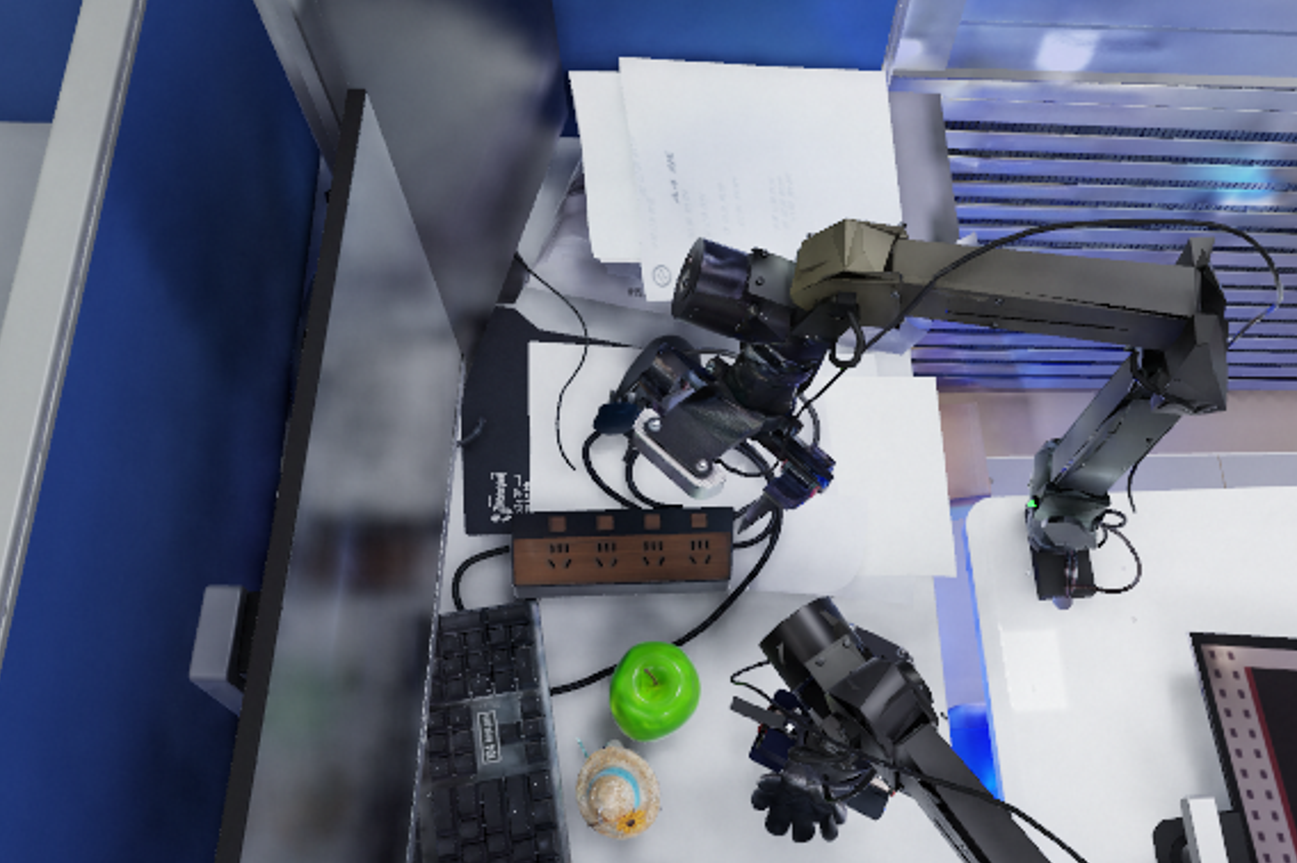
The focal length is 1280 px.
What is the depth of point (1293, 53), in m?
1.44
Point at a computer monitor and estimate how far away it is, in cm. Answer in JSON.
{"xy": [368, 658], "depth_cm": 80.8}
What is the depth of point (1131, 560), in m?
1.24
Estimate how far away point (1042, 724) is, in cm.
116.3
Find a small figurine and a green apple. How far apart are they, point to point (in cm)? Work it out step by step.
Small figurine: pixel (608, 786), depth ~ 103.1 cm
Green apple: pixel (649, 672), depth ~ 106.6 cm
Gap in the image plane ~ 8.8 cm
Depth gap = 106.6 - 103.1 = 3.5 cm
Distance = sqrt(gap in the image plane**2 + depth gap**2) = sqrt(8.8**2 + 3.5**2) = 9.5 cm
